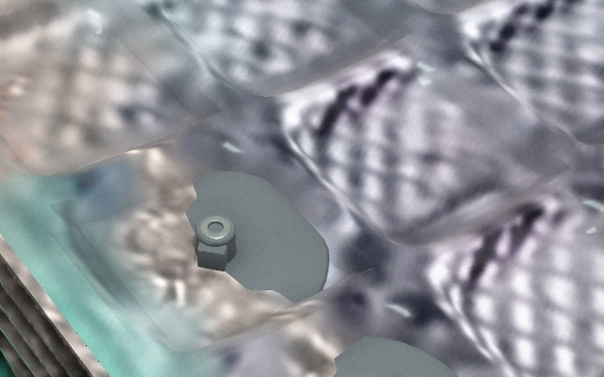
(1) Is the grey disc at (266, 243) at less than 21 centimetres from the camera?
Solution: nope
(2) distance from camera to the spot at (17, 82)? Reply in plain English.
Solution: From the lens, the spot at (17, 82) is about 42.5 centimetres away.
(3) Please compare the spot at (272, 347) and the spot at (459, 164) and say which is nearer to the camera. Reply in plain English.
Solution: When the spot at (272, 347) and the spot at (459, 164) are compared by distance to the camera, the closer is the spot at (272, 347).
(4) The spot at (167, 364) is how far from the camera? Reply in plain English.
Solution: The spot at (167, 364) has a depth from the camera of 34.7 centimetres.
